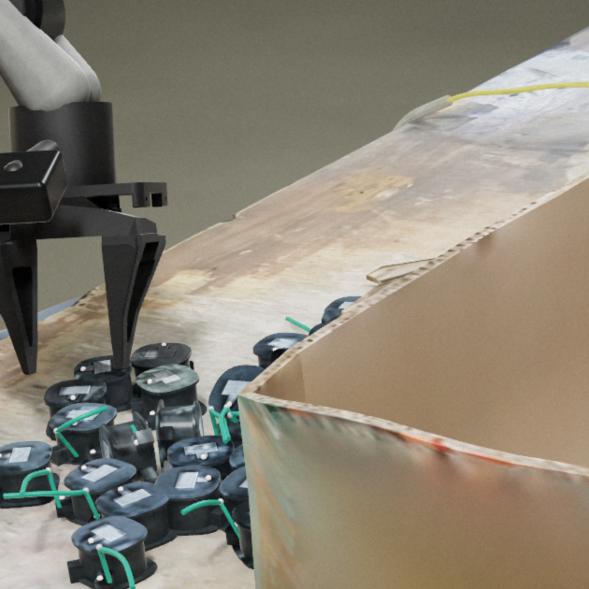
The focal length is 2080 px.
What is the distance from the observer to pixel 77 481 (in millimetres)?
1038

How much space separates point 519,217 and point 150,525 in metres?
0.241

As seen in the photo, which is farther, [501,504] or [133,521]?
[133,521]

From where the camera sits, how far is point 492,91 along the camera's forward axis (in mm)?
1568

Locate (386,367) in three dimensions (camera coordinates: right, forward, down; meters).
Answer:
(0.038, 0.862, 0.030)

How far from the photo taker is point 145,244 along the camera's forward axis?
1.114m

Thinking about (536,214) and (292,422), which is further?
(536,214)

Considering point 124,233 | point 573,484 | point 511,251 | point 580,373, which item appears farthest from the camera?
point 124,233

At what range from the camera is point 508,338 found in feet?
3.050

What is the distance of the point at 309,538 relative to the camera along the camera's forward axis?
2.536 feet

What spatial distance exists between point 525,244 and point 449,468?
232 millimetres

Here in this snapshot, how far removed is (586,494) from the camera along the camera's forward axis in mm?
686

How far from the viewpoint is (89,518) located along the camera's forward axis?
103.6cm

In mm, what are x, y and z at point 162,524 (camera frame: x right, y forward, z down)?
(-64, 1012, 112)

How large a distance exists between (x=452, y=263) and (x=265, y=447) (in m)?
0.156

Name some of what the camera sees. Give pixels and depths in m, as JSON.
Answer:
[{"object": "yellow wire", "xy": [442, 105], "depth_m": 1.594}, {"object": "black component", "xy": [118, 565], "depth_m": 0.972}]

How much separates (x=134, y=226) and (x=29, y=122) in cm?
8.1

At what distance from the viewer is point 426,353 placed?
0.884m
